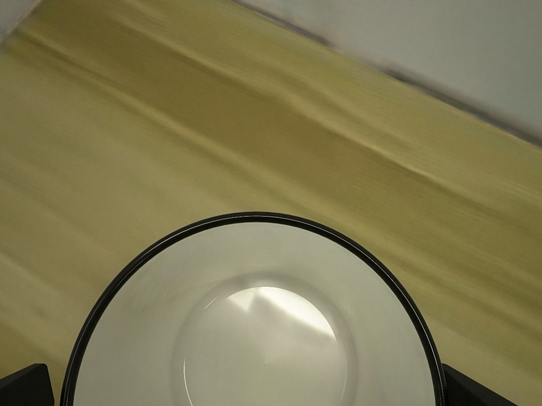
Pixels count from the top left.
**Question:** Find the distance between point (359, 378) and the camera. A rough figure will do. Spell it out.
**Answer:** Sixteen centimetres.

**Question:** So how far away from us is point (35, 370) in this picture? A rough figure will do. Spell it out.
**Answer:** Ten centimetres.

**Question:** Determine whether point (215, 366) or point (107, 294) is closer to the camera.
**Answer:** Point (107, 294).

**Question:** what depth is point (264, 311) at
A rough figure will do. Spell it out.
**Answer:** Eighteen centimetres.

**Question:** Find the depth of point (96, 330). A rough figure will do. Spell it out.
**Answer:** Ten centimetres.

